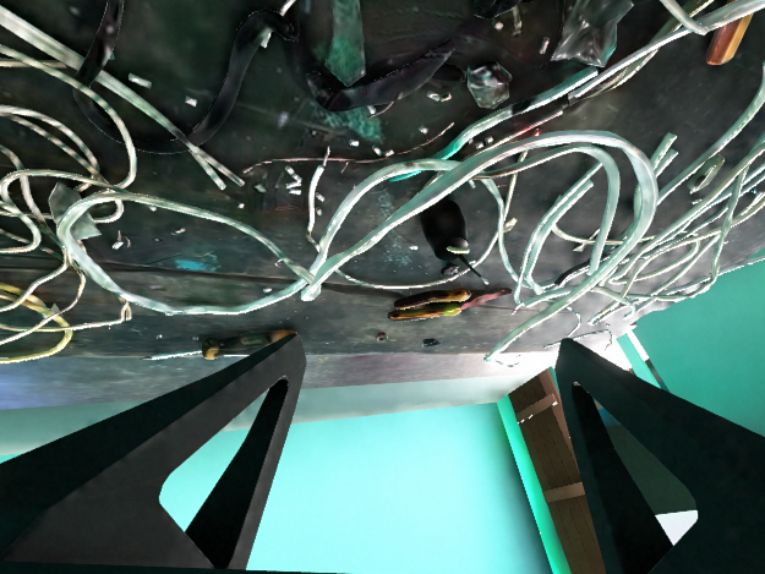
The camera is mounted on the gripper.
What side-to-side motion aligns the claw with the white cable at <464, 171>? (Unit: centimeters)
1.3 centimeters right
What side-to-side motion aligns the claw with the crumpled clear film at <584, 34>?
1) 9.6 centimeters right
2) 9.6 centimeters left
1
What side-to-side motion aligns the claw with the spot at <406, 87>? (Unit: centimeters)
1.8 centimeters left
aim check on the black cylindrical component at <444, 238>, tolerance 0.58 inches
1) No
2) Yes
1
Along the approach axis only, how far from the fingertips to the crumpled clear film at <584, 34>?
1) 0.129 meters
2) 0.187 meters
2
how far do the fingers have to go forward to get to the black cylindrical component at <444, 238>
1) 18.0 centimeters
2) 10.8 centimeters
1
